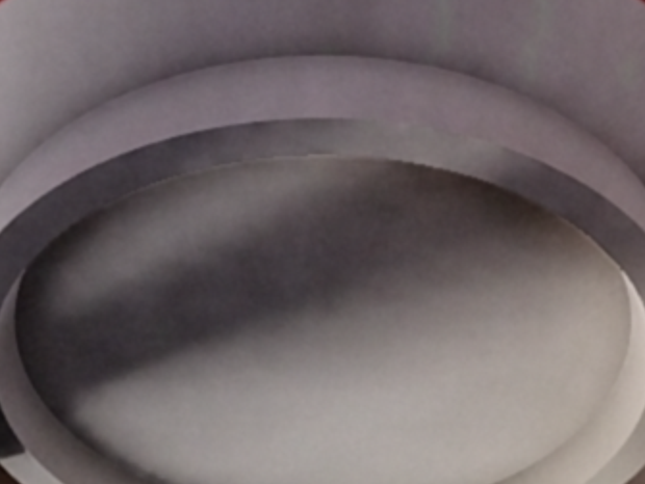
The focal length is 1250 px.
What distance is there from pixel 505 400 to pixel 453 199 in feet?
0.078

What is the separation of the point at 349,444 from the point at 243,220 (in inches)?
1.11

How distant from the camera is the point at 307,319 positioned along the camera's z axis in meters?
0.094

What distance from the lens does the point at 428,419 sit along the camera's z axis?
104mm

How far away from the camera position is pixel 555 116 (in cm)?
8.2

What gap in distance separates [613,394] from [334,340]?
23mm

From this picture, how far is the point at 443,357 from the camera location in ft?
0.321

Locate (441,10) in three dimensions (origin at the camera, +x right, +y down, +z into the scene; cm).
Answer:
(0.8, -1.5, 7.9)

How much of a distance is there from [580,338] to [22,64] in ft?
0.151

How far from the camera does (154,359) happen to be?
0.098m

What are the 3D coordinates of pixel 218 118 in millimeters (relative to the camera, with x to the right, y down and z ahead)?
(-6, -7, 76)

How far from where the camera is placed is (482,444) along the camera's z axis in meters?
0.106

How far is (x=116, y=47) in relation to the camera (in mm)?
81

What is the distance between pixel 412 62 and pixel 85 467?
48 mm

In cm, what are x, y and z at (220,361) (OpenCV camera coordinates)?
(-0.8, 0.9, 9.8)

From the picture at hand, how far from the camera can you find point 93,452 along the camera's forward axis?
0.352 ft

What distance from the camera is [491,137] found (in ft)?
0.251
